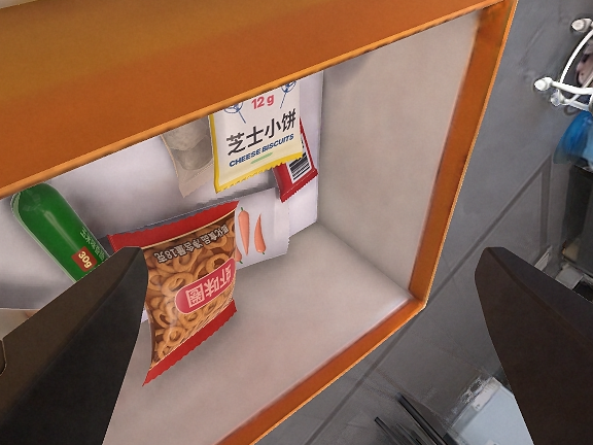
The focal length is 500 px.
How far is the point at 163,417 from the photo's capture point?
27.6 cm

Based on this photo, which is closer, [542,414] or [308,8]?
[542,414]

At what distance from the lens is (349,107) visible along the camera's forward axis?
305mm

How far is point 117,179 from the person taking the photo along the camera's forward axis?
9.91 inches

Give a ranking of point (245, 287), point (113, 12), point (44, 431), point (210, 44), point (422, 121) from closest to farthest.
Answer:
point (44, 431) < point (210, 44) < point (113, 12) < point (422, 121) < point (245, 287)

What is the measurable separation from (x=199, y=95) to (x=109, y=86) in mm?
26

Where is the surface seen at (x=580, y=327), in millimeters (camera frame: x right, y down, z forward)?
(46, 17, 83)

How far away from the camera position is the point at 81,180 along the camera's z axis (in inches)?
9.38

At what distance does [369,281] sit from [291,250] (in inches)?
2.44

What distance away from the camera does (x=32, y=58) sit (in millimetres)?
149

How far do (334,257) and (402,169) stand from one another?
99mm

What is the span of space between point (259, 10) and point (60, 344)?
142mm

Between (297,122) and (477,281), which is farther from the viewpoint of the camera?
(297,122)

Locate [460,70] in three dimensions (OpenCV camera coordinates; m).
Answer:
(0.077, -0.071, 0.234)

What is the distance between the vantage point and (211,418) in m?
0.276

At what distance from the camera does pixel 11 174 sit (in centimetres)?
10.7

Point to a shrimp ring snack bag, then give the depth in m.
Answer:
(201, 244), 0.253 m

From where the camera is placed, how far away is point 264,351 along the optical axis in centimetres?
30.8
